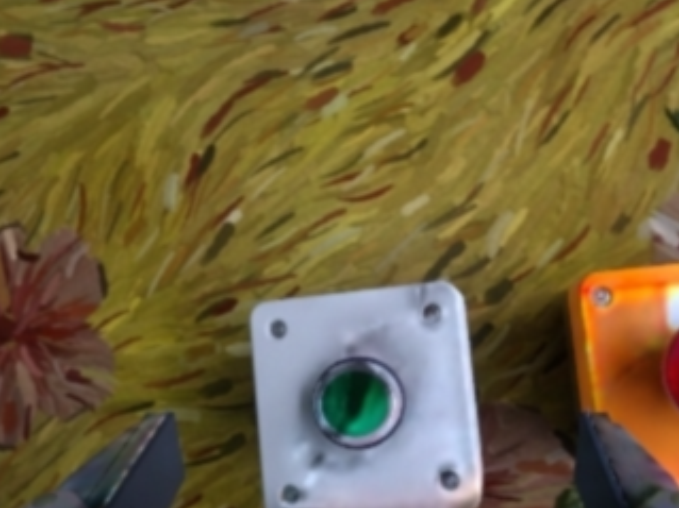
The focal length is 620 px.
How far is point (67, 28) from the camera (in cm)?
31.9
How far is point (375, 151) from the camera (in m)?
0.294
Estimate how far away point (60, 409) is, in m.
0.300
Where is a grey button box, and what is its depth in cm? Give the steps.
Location: (394, 377)
Edges: (257, 415), (474, 395)
Size in the image = sqrt((474 - 257)^2 + (415 - 395)^2) = 218 px
Actual size ≈ 7.3 cm
Depth = focal length * actual size / size in the image = 620 * 7.3 / 218 = 20.8 cm
